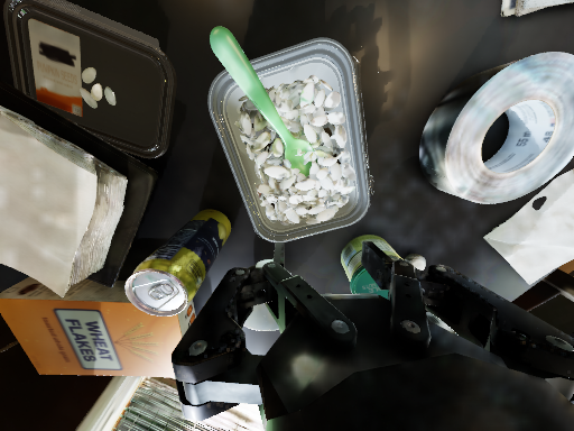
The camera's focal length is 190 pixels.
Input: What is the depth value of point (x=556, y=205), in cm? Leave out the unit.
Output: 28.8
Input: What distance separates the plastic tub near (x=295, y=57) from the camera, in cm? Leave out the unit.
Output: 17.0
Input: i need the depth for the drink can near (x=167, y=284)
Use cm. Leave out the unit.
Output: 16.5
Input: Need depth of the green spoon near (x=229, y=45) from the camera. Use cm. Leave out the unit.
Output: 15.2
